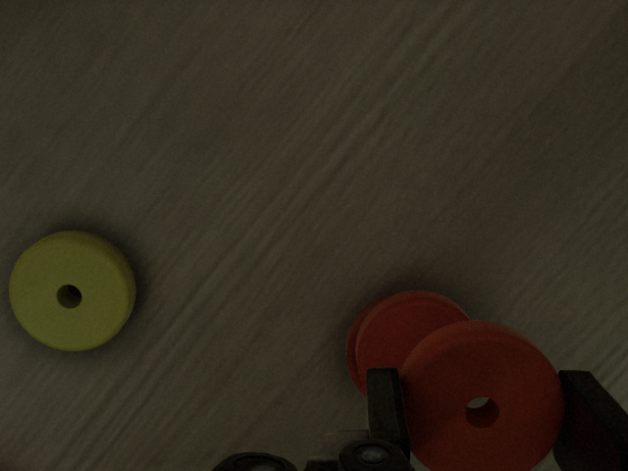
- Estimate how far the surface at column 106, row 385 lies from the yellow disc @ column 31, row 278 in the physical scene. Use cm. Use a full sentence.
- The Euclidean distance from the yellow disc @ column 31, row 278 to the surface at column 106, row 385 measures 4.4 centimeters.
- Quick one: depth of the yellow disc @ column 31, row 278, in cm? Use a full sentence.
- Measured from the camera, the yellow disc @ column 31, row 278 is 21.5 centimeters away.
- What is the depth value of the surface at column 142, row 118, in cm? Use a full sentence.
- The range from the camera to the surface at column 142, row 118 is 21.4 centimeters.
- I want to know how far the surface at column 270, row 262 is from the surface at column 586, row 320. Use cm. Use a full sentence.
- The straight-line distance between the surface at column 270, row 262 and the surface at column 586, row 320 is 10.3 centimeters.
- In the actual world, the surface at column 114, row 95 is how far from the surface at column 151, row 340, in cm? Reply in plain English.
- Straight-line distance, the surface at column 114, row 95 to the surface at column 151, row 340: 7.8 centimeters.
